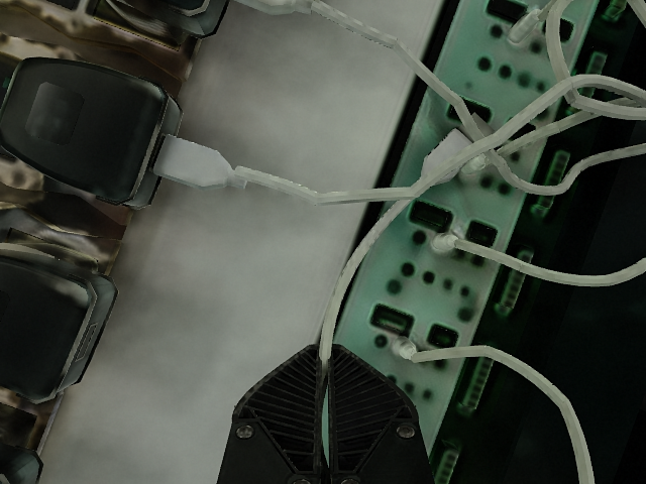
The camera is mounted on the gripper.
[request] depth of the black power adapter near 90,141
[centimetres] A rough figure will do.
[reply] 17 cm
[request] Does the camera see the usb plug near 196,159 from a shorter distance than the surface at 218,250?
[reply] yes
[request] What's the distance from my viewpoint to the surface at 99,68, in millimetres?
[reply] 166 mm
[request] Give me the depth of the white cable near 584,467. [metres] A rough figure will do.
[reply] 0.15 m
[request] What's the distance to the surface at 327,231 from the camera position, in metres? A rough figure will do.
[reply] 0.22 m
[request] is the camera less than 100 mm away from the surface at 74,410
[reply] no
